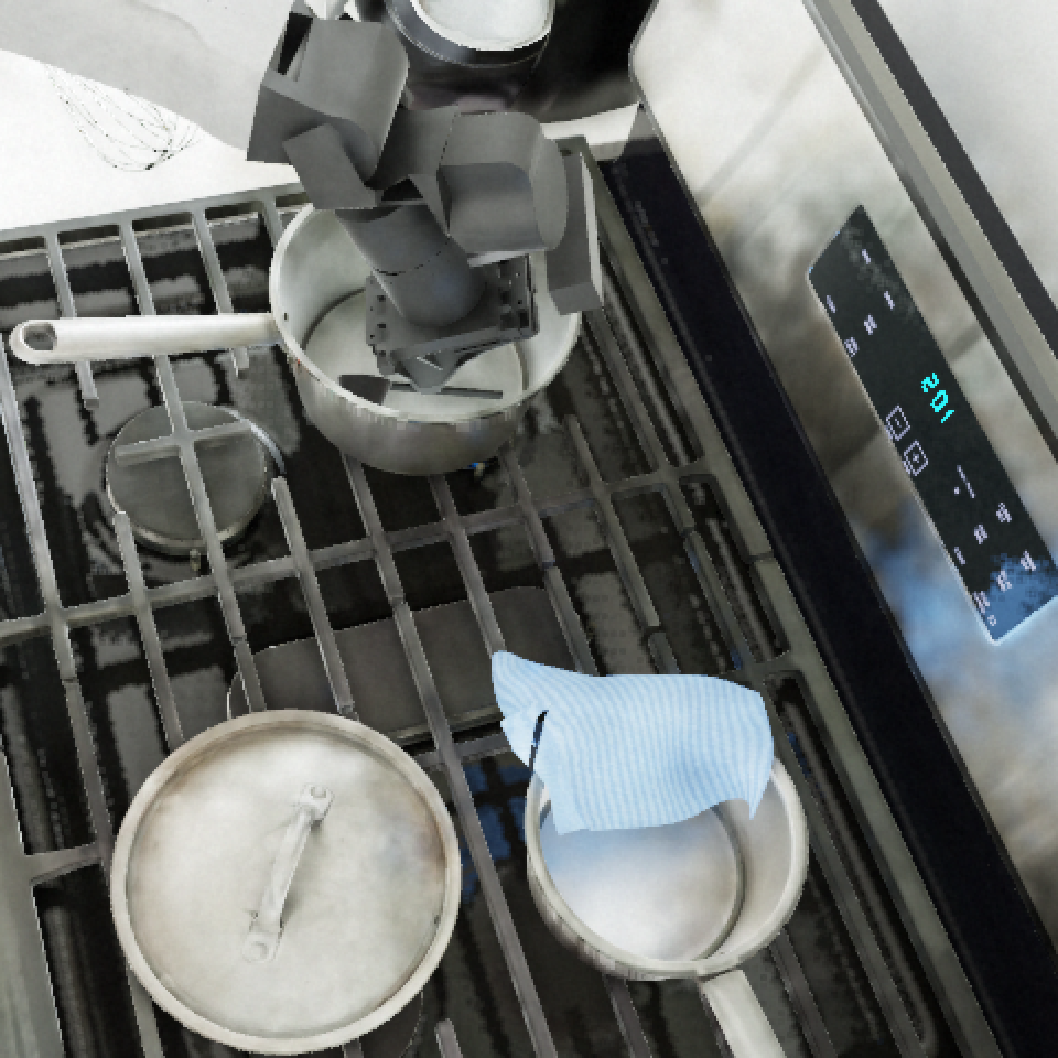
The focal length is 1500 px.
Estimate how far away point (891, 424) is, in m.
0.867
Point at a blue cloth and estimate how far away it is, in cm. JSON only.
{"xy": [633, 752], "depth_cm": 82.9}
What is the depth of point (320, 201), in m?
0.769
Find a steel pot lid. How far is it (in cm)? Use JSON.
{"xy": [247, 937], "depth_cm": 81.6}
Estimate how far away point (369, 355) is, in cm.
101.4
